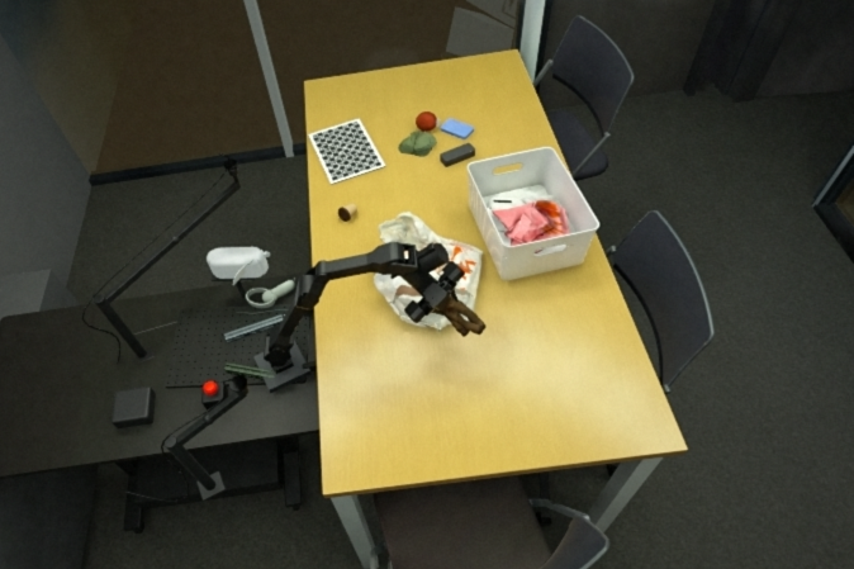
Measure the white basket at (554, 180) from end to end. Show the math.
True span ~ 32.9 cm
Endpoints: (477, 224), (585, 199)
Span in the image = sqrt((585 - 477)**2 + (224 - 199)**2) = 111 px
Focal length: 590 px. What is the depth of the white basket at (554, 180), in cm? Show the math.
Depth = focal length * true span / span in the image = 590 * 32.9 / 111 = 174.9 cm
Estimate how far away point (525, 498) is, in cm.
166.3
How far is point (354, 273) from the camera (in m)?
1.482
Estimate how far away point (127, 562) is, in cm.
246.7
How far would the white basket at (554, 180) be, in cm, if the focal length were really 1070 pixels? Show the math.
Depth = focal length * true span / span in the image = 1070 * 32.9 / 111 = 317.1 cm
